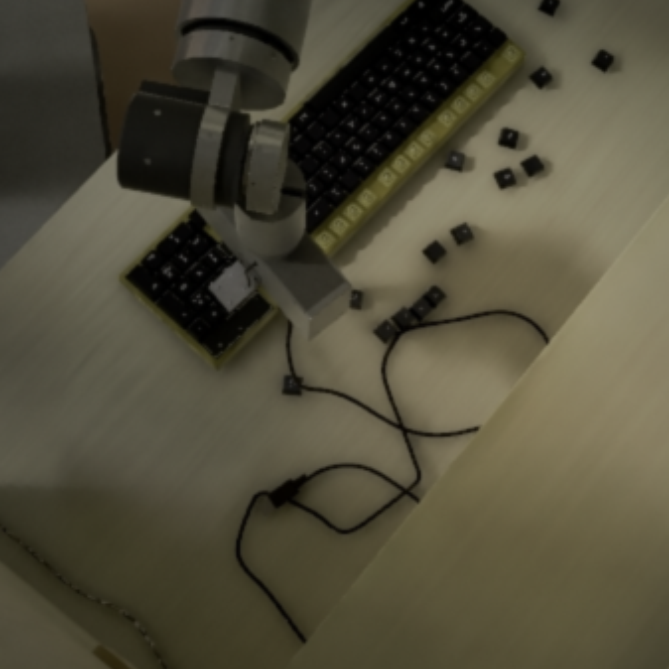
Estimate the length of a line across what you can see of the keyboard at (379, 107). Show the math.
Physical span ≈ 12.6 cm
Edge pixels: (337, 65), (428, 156)
Span in the image = √((428 - 337)² + (156 - 65)²) = 129 px
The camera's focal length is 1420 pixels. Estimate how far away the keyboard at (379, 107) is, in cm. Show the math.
Depth = focal length · physical span / span in the image = 1420 · 12.6 / 129 = 138.7 cm
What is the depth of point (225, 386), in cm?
128.0
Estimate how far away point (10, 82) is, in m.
1.713
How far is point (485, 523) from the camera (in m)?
1.036
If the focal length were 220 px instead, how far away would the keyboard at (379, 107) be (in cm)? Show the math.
Depth = focal length · physical span / span in the image = 220 · 12.6 / 129 = 21.5 cm
